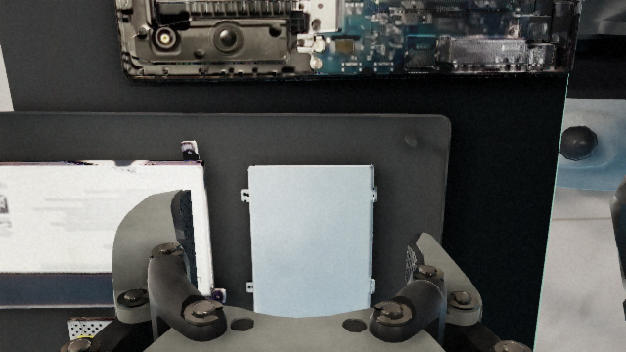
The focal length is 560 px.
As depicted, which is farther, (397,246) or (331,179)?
(397,246)

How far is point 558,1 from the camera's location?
0.294m

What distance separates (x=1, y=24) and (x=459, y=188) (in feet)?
0.909

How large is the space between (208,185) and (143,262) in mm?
178

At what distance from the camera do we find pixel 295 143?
32.6 cm

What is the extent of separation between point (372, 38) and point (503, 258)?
164 mm

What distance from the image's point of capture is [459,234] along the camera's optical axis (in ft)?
1.140

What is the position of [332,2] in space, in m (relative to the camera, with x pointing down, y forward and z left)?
(-0.092, 0.294, -0.010)

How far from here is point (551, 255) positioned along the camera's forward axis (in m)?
1.190

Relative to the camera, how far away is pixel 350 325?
0.128 metres

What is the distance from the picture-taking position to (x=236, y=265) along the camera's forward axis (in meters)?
0.351

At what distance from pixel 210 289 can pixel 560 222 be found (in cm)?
100.4

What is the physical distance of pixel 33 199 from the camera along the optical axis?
0.329m

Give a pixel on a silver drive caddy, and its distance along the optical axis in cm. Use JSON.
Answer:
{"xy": [312, 212], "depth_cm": 33.3}

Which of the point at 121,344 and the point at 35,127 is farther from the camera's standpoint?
the point at 35,127

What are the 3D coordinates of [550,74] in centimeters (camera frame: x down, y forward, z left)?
(-5.5, 30.4, -12.9)

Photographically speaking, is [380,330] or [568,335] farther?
[568,335]

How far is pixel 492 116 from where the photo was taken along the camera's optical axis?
0.324 meters
